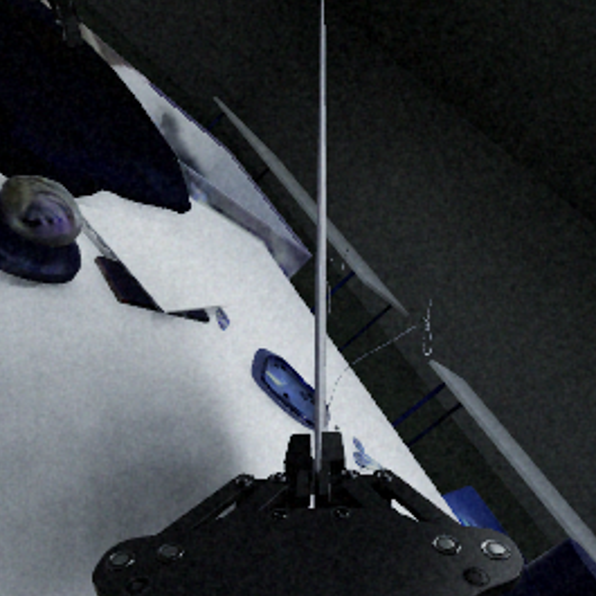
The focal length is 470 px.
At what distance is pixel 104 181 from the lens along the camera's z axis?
28.02 inches

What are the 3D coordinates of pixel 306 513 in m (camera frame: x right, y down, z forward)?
(0.003, 0.054, 0.110)

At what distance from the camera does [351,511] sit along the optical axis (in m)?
0.11

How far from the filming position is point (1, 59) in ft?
2.05

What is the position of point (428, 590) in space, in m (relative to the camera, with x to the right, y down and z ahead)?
(0.026, 0.057, 0.084)

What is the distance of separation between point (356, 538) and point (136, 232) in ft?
2.17

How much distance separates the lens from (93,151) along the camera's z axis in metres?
0.69

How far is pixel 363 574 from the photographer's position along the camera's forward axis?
0.09m

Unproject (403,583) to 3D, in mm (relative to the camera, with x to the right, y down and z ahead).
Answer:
(21, 57, 86)

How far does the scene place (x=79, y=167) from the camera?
2.053 feet

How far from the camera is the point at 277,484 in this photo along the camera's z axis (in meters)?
0.13

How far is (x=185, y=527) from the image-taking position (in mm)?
115

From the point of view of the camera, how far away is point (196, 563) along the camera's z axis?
0.10m
